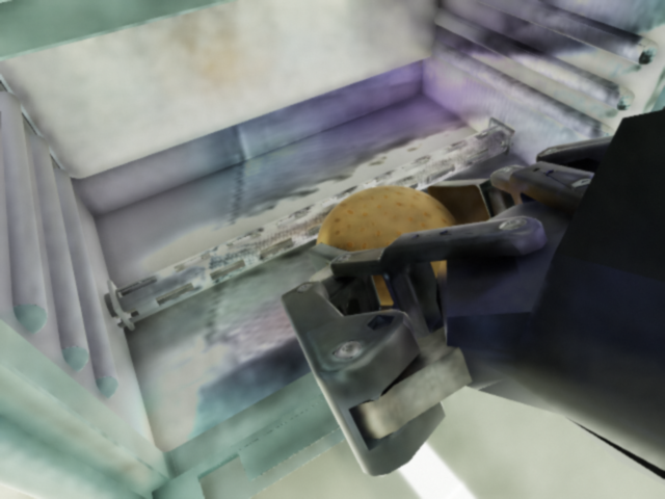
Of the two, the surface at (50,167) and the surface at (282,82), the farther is the surface at (282,82).
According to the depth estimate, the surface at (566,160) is 15.4 cm from the camera.
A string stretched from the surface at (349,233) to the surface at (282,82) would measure 11.6 cm.
